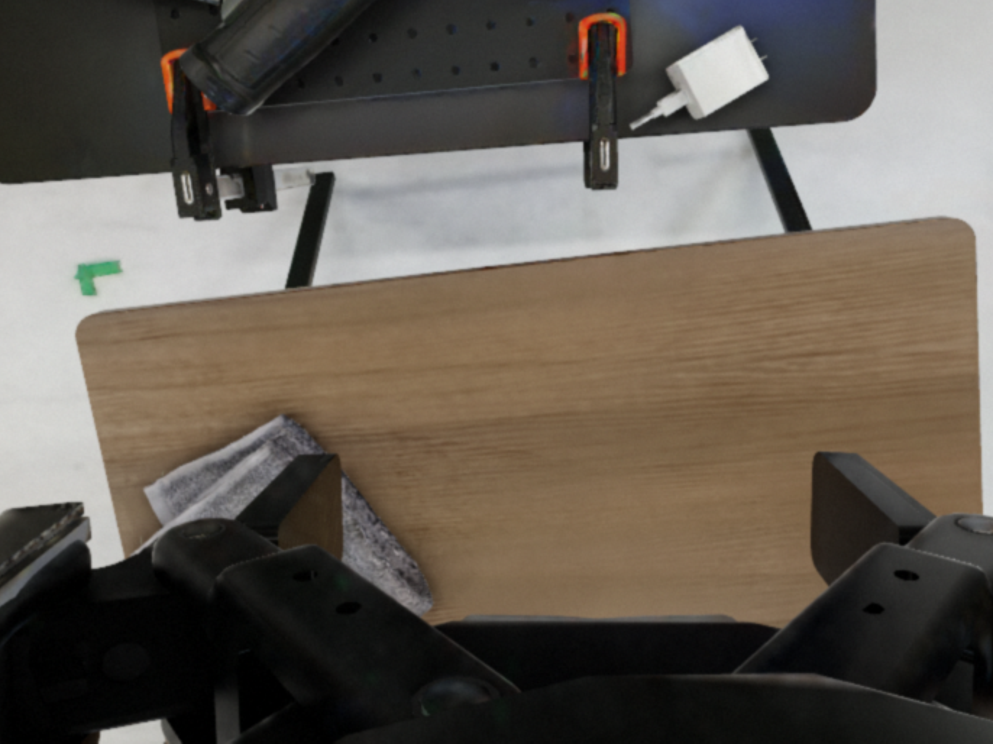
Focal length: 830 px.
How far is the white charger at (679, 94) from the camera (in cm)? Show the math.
True size ≈ 8.9 cm
Edge pixels: (629, 124), (755, 51)
Size in the image = √((755 - 629)² + (124 - 51)²) = 146 px
Distance from the camera = focal length · true size / size in the image = 830 · 8.9 / 146 = 50.6 cm
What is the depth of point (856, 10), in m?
0.523
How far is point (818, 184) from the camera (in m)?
1.247
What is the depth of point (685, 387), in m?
0.577
